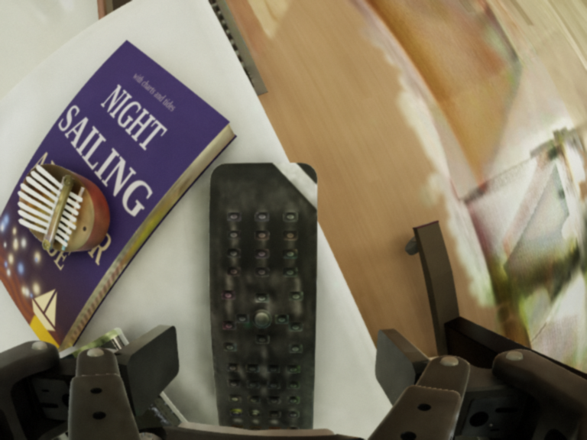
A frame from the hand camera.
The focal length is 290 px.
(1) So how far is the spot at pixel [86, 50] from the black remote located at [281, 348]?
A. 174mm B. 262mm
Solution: B.
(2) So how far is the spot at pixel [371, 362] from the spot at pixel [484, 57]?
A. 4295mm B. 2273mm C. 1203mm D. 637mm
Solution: C.
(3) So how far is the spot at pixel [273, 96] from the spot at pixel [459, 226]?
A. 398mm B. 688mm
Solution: B.
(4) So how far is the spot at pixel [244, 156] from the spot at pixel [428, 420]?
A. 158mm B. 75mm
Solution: A.
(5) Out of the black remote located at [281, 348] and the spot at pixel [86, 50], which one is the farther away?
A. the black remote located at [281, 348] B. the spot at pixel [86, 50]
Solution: B.
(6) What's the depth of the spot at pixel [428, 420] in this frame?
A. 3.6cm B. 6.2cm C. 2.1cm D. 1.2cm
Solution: A.
